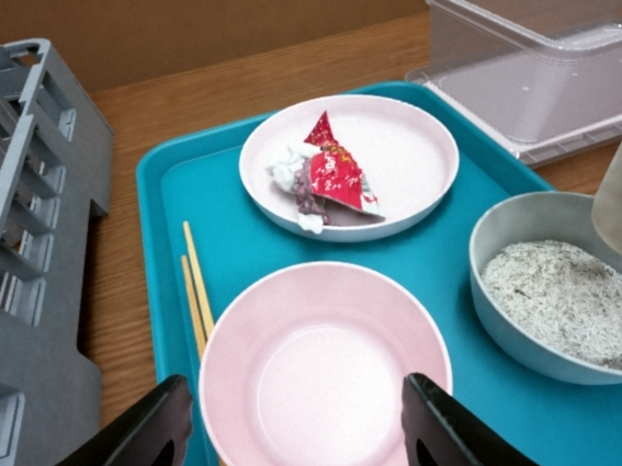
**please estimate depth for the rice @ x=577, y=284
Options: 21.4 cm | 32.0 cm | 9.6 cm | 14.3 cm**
21.4 cm

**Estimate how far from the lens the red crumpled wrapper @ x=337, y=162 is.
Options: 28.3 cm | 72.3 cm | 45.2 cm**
28.3 cm

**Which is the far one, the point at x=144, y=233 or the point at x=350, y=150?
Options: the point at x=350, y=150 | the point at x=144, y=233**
the point at x=350, y=150

